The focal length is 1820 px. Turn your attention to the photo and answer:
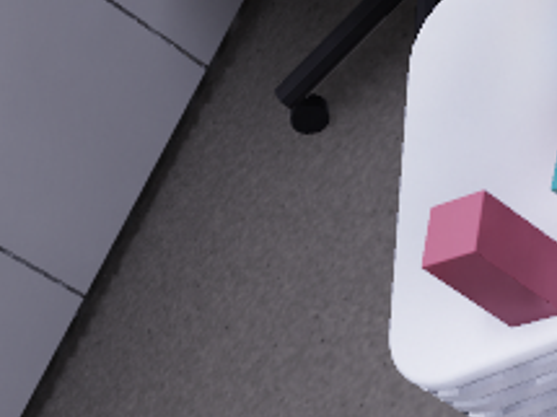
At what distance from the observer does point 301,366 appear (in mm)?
2348

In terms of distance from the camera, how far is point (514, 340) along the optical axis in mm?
1180

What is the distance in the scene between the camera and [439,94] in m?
1.368

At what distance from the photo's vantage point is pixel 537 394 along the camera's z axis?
121.3 centimetres

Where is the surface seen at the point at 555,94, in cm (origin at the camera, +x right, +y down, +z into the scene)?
(19.3, -7.9, 126.9)

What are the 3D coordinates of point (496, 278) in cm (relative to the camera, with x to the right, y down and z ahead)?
(13.5, 4.4, 113.2)

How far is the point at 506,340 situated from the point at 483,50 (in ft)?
0.867

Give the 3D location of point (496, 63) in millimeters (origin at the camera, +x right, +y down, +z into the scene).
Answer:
(159, -106, 1335)

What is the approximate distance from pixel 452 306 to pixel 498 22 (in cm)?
24.1

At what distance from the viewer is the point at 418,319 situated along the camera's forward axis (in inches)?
49.63

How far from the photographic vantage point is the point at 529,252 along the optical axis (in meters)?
1.146

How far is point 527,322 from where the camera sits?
1175 millimetres

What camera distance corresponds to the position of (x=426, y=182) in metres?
1.328

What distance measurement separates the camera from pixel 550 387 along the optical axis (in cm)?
120.3
